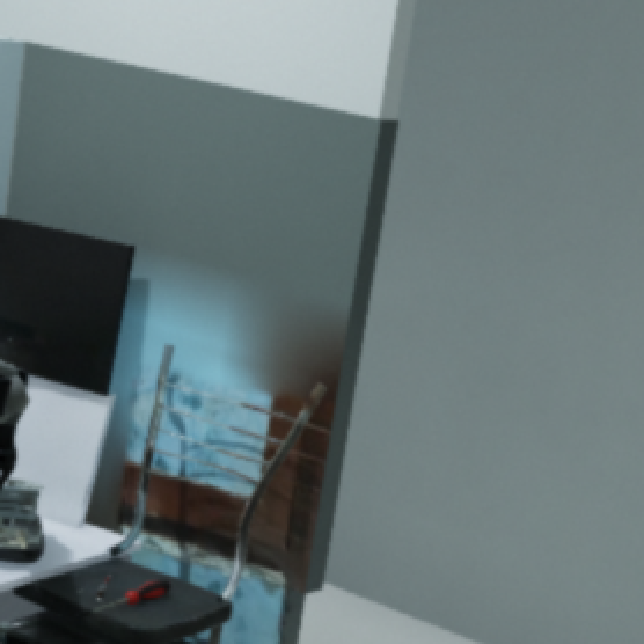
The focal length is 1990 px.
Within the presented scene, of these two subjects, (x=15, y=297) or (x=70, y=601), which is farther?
(x=15, y=297)

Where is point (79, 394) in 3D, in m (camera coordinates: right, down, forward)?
(-0.470, 0.142, 3.870)

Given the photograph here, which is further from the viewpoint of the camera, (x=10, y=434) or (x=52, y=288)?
(x=52, y=288)

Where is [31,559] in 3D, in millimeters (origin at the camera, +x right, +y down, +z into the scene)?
(-521, 425, 3557)

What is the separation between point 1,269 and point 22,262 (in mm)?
53

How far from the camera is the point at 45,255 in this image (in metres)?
3.905

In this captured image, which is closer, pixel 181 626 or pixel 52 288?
pixel 181 626

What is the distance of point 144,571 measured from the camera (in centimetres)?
369.7

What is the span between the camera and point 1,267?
3.958 m

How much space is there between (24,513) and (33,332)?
1.352 feet

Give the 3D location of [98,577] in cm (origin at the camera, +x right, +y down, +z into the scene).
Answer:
(-40.8, 46.6, 361.7)

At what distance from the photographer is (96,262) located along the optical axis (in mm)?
3845

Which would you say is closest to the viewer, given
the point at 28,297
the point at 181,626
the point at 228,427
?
the point at 181,626

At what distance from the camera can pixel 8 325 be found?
155.27 inches

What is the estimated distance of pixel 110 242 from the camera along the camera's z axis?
383.0 centimetres

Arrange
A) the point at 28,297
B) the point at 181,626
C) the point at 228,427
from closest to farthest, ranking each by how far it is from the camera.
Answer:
the point at 181,626, the point at 228,427, the point at 28,297

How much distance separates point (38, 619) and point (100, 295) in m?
0.666

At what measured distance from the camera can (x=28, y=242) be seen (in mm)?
3926

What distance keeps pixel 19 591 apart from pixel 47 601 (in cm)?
7.2

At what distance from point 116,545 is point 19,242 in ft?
2.121

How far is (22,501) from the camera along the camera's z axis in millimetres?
3664

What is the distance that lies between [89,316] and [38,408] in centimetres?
22.2

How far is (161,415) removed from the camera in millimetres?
3743
